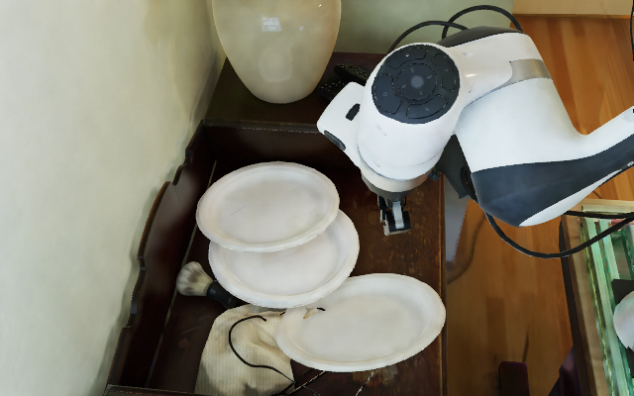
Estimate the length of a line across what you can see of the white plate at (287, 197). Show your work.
Real size ≈ 25.8 cm
Opposite edges: (196, 219), (338, 195)
Apparent size = √((338 - 196)² + (219 - 195)²) = 144 px
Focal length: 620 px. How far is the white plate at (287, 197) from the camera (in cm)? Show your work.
Distance = focal length × real size / apparent size = 620 × 25.8 / 144 = 111.1 cm
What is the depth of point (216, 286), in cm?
101.9
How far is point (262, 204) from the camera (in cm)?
113.5
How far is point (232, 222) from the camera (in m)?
1.102
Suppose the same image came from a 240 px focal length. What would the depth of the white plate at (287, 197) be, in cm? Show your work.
Distance = focal length × real size / apparent size = 240 × 25.8 / 144 = 43.0 cm
